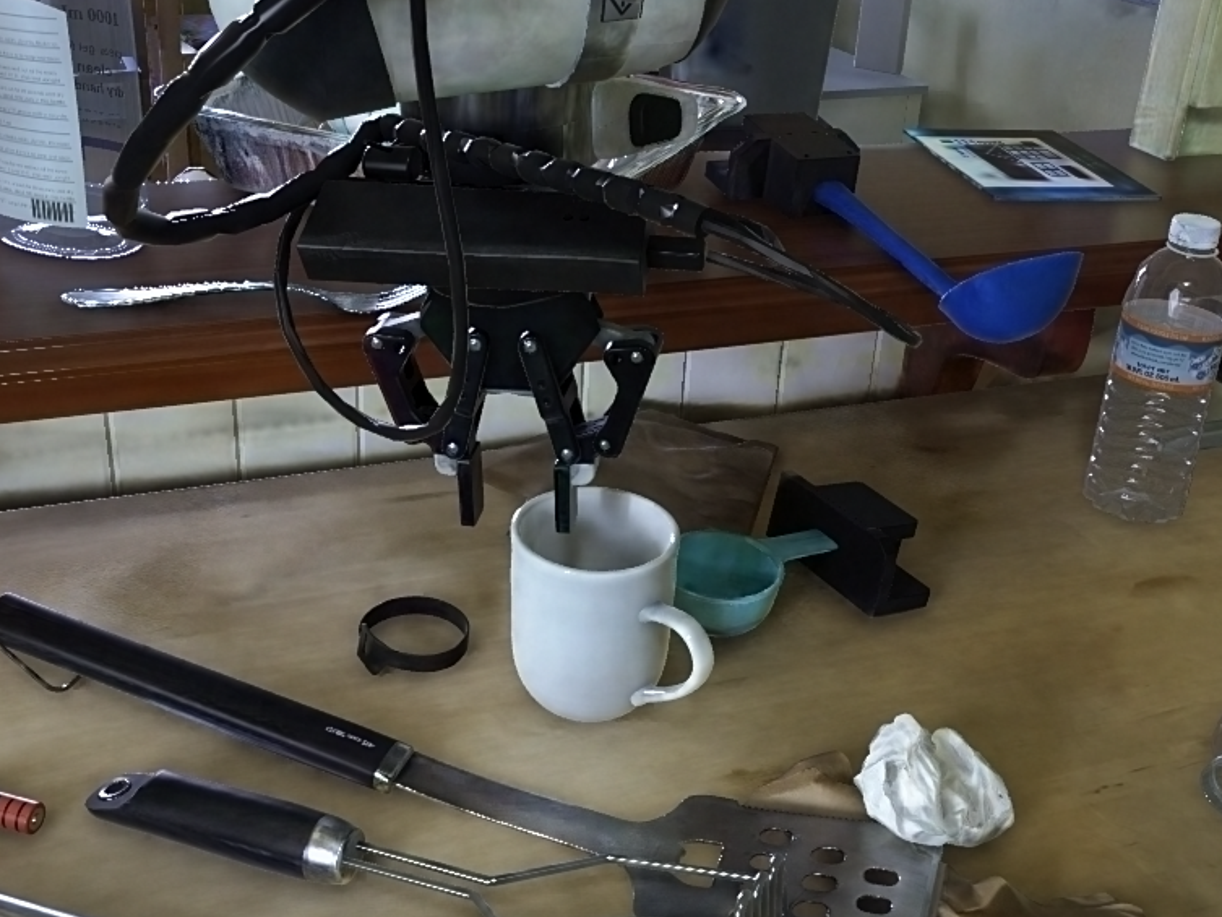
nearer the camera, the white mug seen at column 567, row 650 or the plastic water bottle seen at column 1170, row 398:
The white mug
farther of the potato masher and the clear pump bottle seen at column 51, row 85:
The clear pump bottle
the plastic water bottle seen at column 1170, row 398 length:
0.179 m
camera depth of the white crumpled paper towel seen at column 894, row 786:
0.609 m
